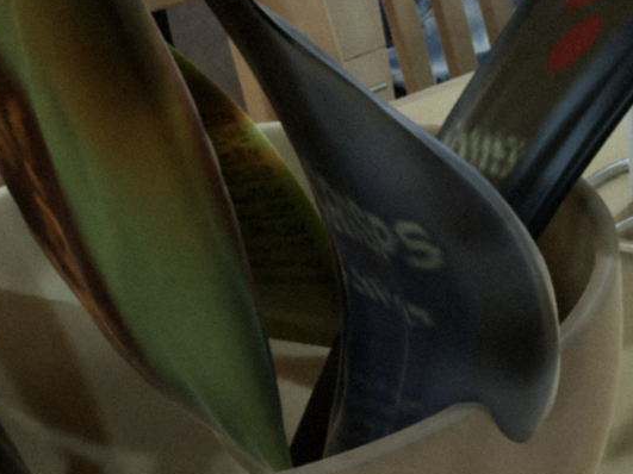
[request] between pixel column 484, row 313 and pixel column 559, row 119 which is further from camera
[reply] pixel column 559, row 119
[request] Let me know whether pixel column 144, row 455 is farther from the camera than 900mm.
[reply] no
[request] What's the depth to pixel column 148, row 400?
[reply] 670mm
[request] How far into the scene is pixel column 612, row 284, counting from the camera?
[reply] 503mm
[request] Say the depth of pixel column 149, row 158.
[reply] 455mm
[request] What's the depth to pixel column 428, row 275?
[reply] 432mm
